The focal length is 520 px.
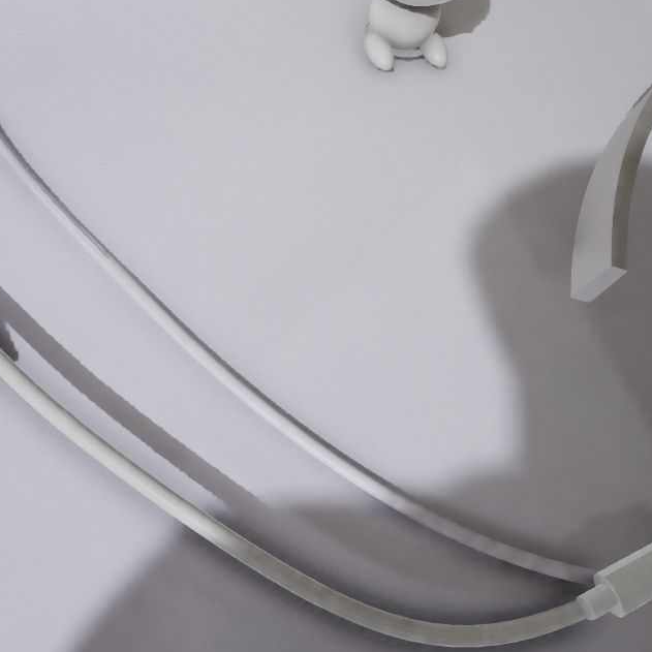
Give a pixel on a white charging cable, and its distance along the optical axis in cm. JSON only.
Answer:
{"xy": [576, 577], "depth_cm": 13.6}

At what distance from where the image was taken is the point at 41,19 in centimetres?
19.3

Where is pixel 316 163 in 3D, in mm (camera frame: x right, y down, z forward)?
(-3, -58, 185)

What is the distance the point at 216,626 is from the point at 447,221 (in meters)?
0.142

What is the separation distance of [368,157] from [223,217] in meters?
0.060

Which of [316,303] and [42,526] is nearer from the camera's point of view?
[42,526]

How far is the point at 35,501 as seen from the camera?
126 millimetres

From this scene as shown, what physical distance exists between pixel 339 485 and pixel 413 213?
9.7 cm

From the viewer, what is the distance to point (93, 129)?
0.175 meters

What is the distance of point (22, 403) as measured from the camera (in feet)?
0.442

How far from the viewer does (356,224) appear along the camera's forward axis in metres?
0.176

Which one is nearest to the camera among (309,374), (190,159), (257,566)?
(257,566)

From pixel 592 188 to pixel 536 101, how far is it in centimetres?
5.1

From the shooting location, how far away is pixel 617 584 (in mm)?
131

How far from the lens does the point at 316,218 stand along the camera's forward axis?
0.175m

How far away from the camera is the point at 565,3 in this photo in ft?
0.825

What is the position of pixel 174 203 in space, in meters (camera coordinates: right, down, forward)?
(-0.050, -0.041, 0.168)

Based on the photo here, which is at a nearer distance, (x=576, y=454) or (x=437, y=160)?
(x=576, y=454)

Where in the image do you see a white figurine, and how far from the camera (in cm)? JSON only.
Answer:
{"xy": [407, 19], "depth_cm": 20.1}
